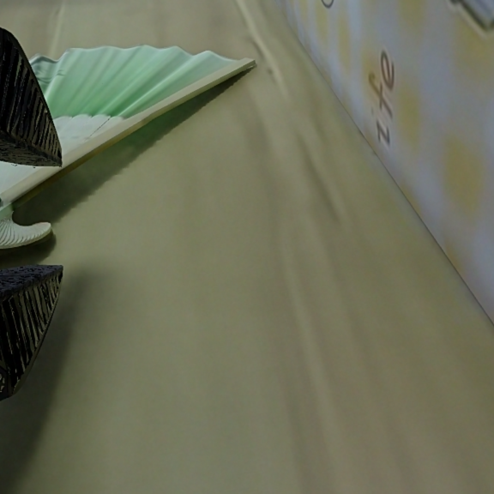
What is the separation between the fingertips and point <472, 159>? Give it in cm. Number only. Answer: 13.8
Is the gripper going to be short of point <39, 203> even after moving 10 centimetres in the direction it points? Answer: No
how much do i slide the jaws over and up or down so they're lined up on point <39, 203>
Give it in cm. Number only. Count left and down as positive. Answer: [3.4, -0.5]
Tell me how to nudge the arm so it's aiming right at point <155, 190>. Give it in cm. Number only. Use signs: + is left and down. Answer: [-1.3, -1.1]
